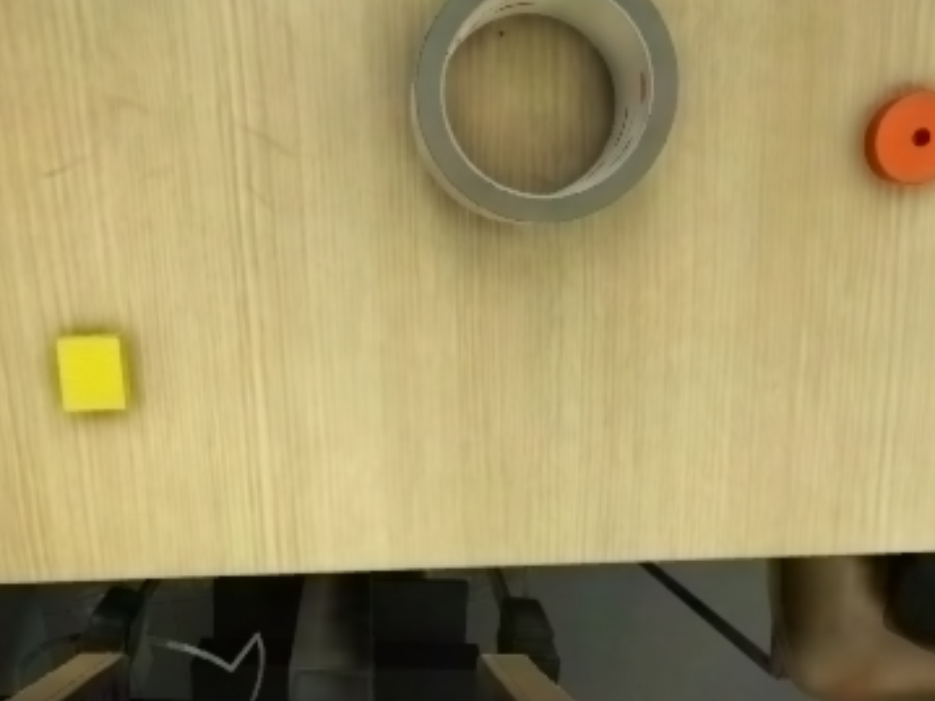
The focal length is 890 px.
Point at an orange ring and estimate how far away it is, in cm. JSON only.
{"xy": [892, 131], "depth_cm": 36.0}
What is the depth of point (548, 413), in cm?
40.1
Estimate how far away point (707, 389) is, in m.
0.397
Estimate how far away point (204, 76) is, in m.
0.371
